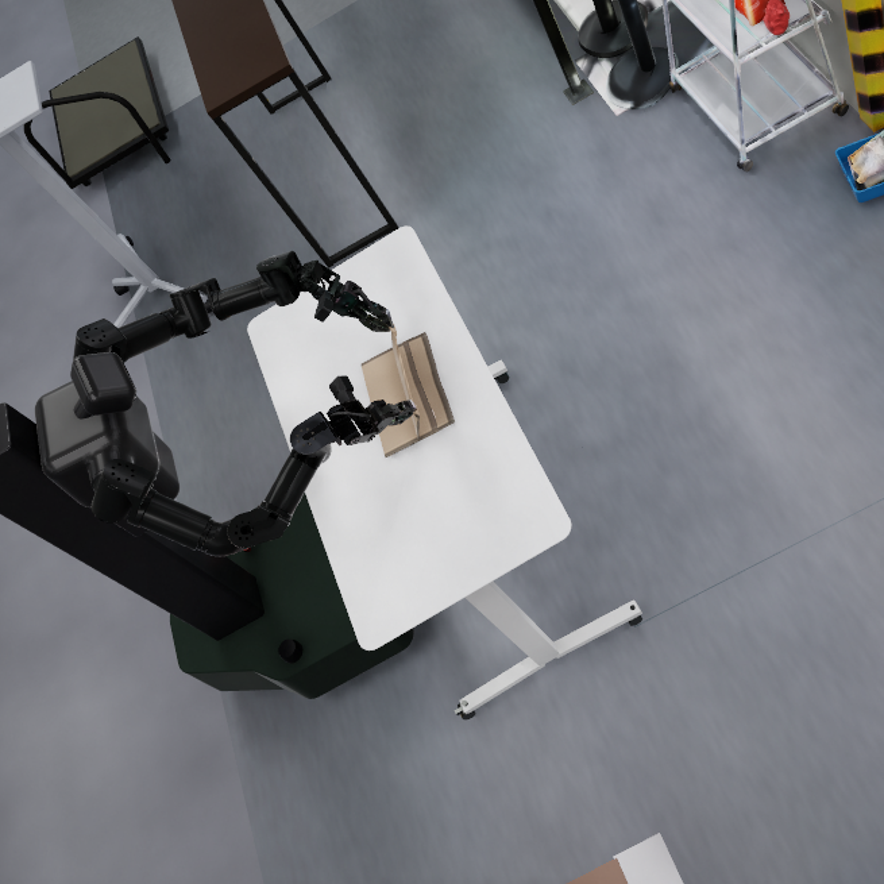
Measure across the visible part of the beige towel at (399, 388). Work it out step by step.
Actual span ≈ 20.4 cm
Endpoints: (369, 398), (438, 376)
Span in the image = sqrt((438 - 369)^2 + (398 - 376)^2) = 72 px
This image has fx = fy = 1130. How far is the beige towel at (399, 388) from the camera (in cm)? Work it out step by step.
Distance from the camera = focal length * actual span / span in the image = 1130 * 20.4 / 72 = 320.2 cm
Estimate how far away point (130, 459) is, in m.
2.62
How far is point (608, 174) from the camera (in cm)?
430.0
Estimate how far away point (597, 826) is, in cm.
305.8
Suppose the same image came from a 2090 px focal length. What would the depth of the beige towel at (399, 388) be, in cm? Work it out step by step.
Distance from the camera = focal length * actual span / span in the image = 2090 * 20.4 / 72 = 592.2 cm
